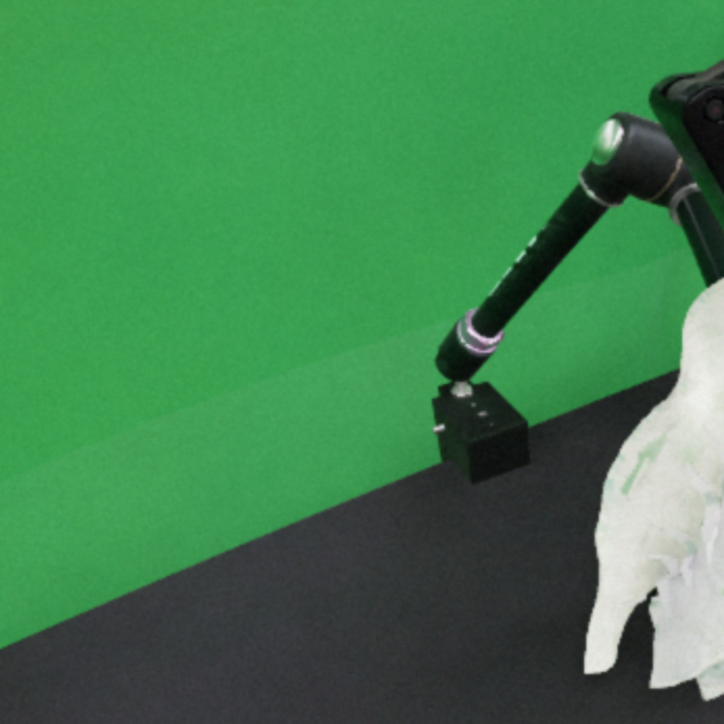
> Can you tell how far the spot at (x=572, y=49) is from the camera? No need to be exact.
Its depth is about 19 inches.
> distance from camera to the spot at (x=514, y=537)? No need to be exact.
It's 16 inches away.
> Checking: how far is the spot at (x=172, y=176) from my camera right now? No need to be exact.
Around 18 inches.
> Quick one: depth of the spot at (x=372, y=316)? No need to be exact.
Around 21 inches.
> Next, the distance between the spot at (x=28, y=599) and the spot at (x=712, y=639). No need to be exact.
Best guess: 22 inches.
